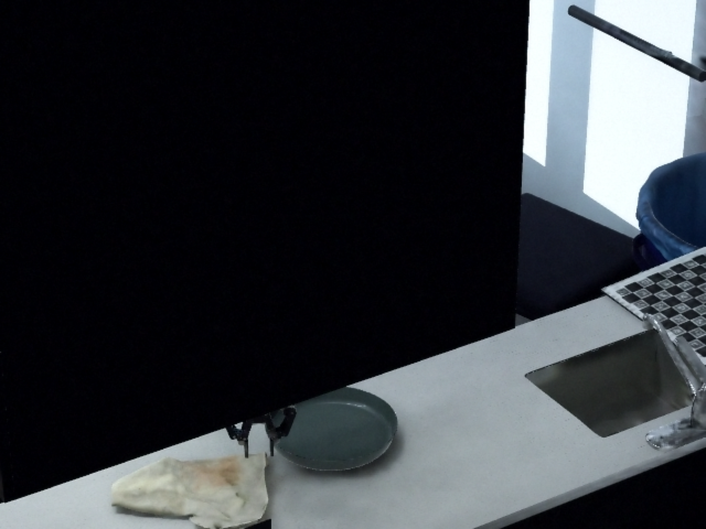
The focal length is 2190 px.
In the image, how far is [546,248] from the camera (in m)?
5.554

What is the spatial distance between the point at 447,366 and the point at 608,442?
0.393m

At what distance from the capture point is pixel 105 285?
305.4 centimetres

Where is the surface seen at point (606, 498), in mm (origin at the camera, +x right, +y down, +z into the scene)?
(444, 411, 3838)

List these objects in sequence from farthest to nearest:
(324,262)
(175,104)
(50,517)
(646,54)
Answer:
(646,54)
(50,517)
(324,262)
(175,104)

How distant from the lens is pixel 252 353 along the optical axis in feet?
10.681

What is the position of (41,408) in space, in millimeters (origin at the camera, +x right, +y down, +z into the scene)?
(-439, 203, 3088)

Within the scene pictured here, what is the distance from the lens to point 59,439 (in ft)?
10.268

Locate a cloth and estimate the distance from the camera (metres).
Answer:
[196,486], 3.991 metres

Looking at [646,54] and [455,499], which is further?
[646,54]

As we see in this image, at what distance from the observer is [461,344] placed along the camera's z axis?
11.437ft

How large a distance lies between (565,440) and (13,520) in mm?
1036

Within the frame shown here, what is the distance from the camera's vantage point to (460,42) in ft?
10.526

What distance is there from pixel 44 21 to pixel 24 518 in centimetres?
135.1

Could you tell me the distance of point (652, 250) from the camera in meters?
4.931

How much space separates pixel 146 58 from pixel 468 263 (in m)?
0.724

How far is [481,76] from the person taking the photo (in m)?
3.260

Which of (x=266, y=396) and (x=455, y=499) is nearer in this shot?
(x=266, y=396)
